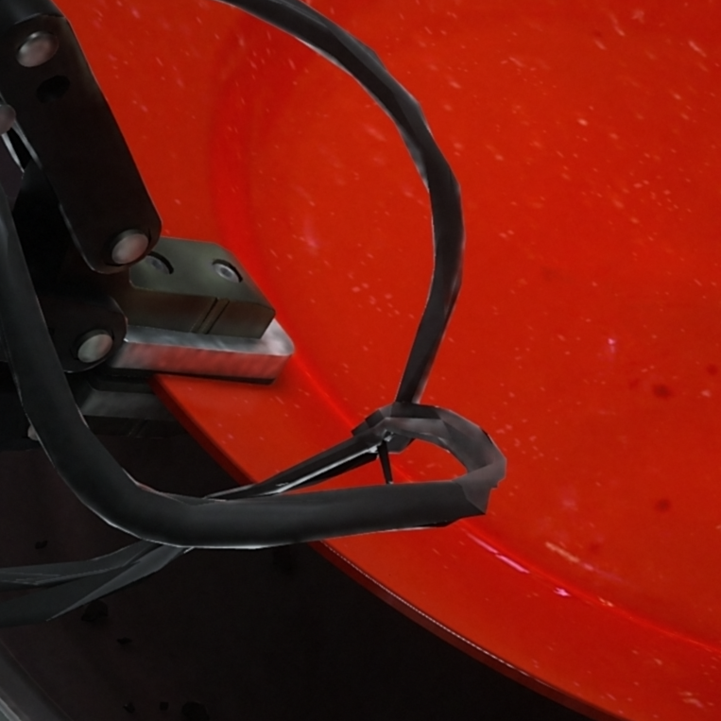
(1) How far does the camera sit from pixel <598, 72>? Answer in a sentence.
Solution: Pixel <598, 72> sits 689 mm from the camera.
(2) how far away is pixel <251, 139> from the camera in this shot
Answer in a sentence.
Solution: The distance from the camera to pixel <251, 139> comes out to 636 mm.
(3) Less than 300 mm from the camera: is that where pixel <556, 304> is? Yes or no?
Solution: no
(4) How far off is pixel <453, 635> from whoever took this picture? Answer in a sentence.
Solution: The scene depth at pixel <453, 635> is 535 mm.
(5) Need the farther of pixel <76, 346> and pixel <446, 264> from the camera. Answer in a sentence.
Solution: Of pixel <76, 346> and pixel <446, 264>, the one with the larger depth is pixel <76, 346>.
